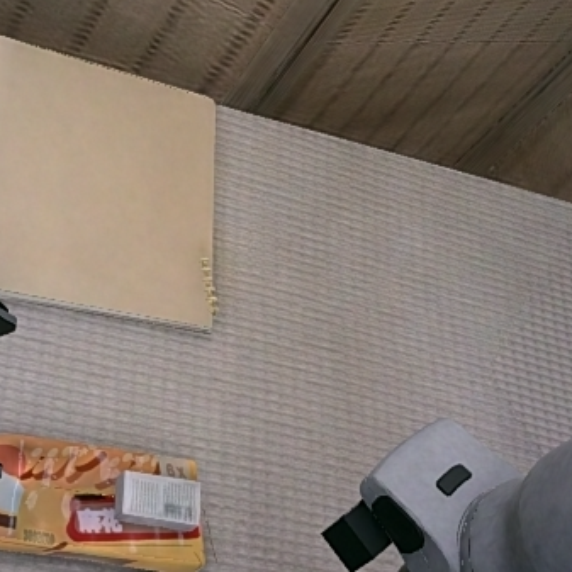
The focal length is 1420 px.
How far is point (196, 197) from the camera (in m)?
1.113
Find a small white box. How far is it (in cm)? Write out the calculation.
Location: (163, 501)
Edges: (115, 495), (200, 507)
Apparent size = sqrt((200 - 115)^2 + (507 - 495)^2) = 86 px
Physical size: about 5.7 cm
Distance from the camera = focal length * physical size / apparent size = 1420 * 5.7 / 86 = 94.1 cm
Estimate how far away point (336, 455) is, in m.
1.055
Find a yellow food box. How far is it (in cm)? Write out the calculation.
Location: (48, 491)
Edges: (87, 559), (102, 446)
Apparent size = sqrt((102 - 87)^2 + (559 - 446)^2) = 114 px
Physical size: about 7.5 cm
Distance from the camera = focal length * physical size / apparent size = 1420 * 7.5 / 114 = 93.4 cm
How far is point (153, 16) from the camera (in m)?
1.412
